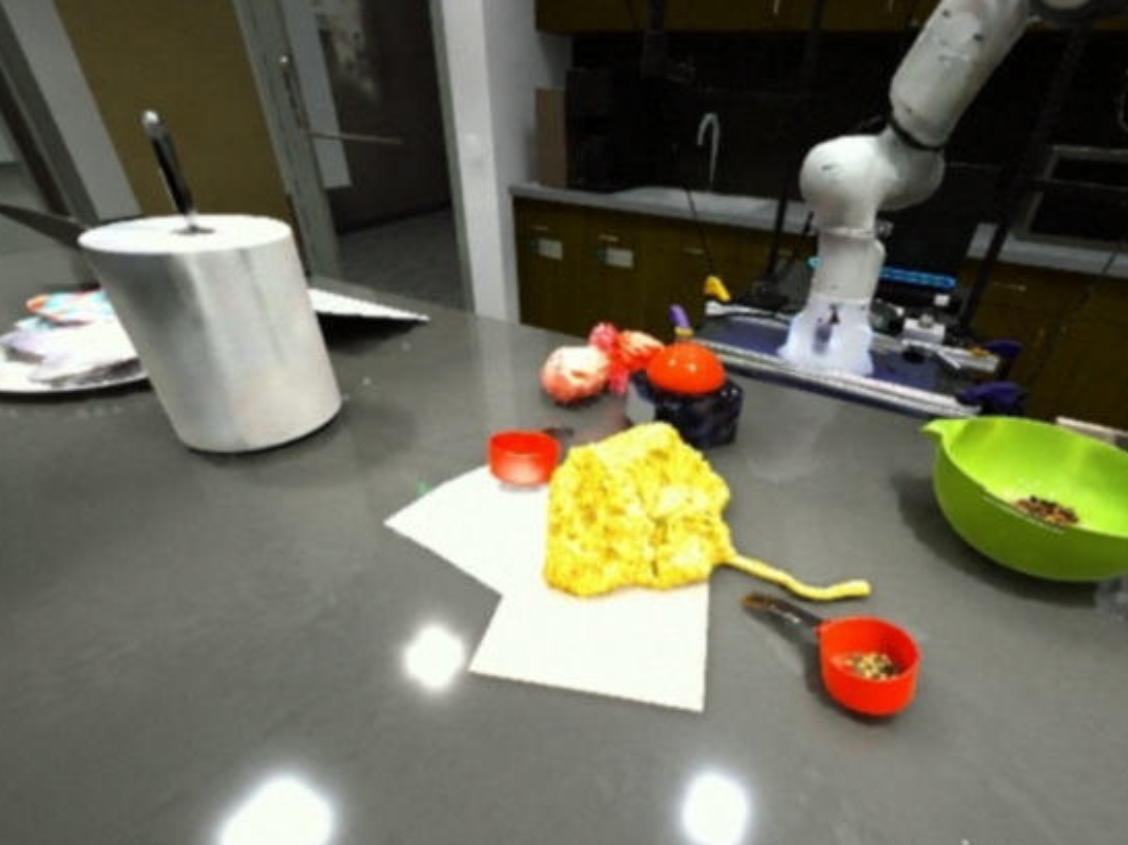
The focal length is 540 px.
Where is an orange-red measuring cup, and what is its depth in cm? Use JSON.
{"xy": [839, 635], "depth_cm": 39.7}
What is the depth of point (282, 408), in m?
0.581
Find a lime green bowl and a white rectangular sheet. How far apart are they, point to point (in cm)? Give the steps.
Lime green bowl: at (1021, 461), depth ≈ 57.1 cm
White rectangular sheet: at (608, 627), depth ≈ 41.8 cm
Gap in the image plane ≈ 45.3 cm
Depth gap = 57.1 − 41.8 = 15.3 cm
Straight-line distance = √(gap in the image plane² + depth gap²) = √(45.3² + 15.3²) = 47.8 cm
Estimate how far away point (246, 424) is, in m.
0.568
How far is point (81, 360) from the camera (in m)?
0.693
